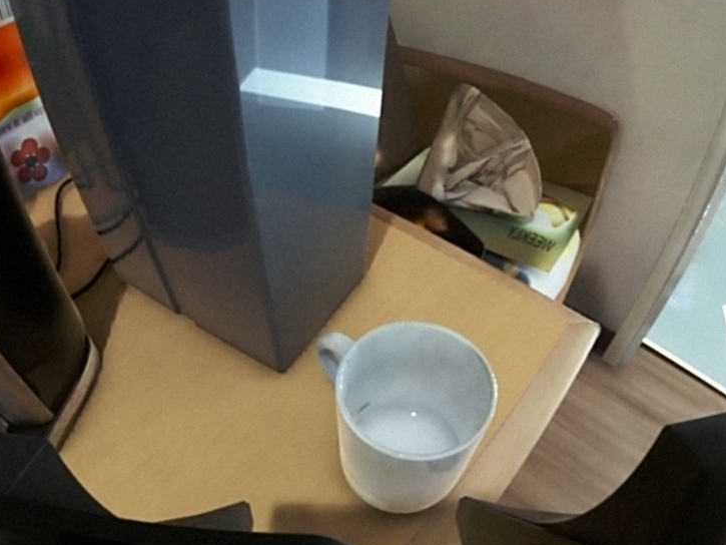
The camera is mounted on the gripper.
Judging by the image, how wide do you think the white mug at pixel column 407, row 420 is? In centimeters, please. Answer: 7.6 cm
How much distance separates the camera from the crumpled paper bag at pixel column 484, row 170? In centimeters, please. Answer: 85.6 cm
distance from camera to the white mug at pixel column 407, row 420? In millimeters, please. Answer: 283 mm
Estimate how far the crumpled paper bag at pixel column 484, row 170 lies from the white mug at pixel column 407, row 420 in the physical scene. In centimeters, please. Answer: 68.5 cm
